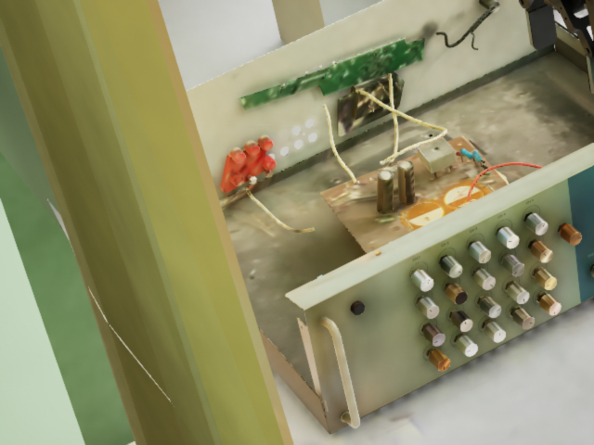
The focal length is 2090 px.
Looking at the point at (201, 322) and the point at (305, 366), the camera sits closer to the point at (201, 322).
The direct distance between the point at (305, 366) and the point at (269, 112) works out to 0.32 metres.
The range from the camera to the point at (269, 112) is 2.12 metres.
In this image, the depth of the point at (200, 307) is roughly 1.48 metres.
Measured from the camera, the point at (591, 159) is 1.83 metres away.
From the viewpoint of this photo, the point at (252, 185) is 2.15 metres away.
